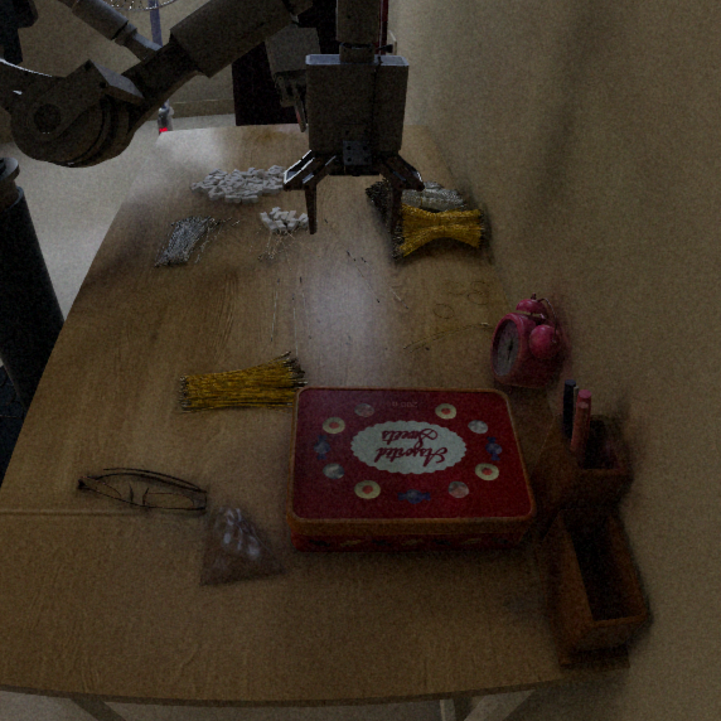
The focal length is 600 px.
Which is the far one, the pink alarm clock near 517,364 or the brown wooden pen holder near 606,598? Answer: pink alarm clock
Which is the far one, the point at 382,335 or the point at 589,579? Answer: point at 382,335
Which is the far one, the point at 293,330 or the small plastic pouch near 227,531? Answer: point at 293,330
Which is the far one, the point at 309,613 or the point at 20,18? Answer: point at 20,18
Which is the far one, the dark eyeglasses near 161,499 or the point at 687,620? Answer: dark eyeglasses near 161,499
